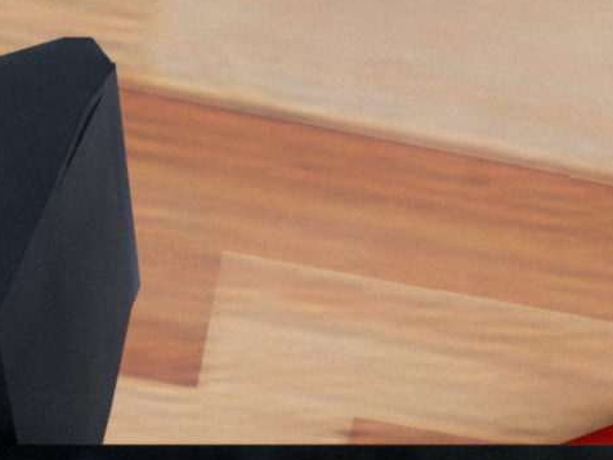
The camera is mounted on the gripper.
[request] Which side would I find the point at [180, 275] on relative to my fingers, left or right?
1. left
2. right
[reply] 1
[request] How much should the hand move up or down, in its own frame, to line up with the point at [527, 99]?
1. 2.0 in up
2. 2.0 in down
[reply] 2
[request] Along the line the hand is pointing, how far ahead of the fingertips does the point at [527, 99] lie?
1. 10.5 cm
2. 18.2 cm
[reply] 1
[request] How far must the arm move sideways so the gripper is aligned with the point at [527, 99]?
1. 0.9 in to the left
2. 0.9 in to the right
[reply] 2
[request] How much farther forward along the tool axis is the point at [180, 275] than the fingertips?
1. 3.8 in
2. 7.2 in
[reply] 1
